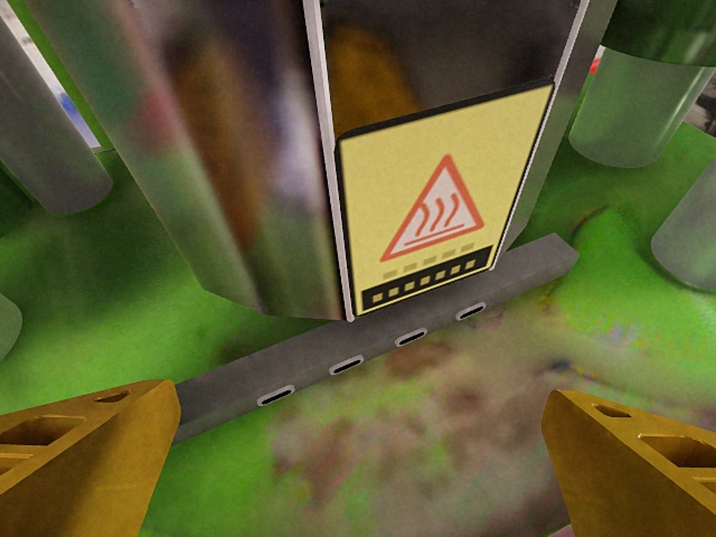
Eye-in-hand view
Query: Check: the spot at pixel x=469, y=103 nearer than 3 centimeters to camera?
[a] No
[b] Yes
Result: a
Query: Please determine whether the spot at pixel x=197, y=131 is closer to the camera than the spot at pixel x=7, y=237.
[a] No
[b] Yes
Result: b
Query: Is the spot at pixel x=401, y=261 further away from the camera than the spot at pixel x=200, y=115?
[a] No
[b] Yes
Result: b
Query: Has the spot at pixel x=620, y=94 got more than 8 centimeters of space between it and the camera?
[a] Yes
[b] No
Result: a
Query: need distance the spot at pixel x=200, y=115 to the spot at pixel x=620, y=94
[a] 20.7 centimeters
[b] 12.0 centimeters
[c] 35.8 centimeters
[d] 7.0 centimeters
Result: a
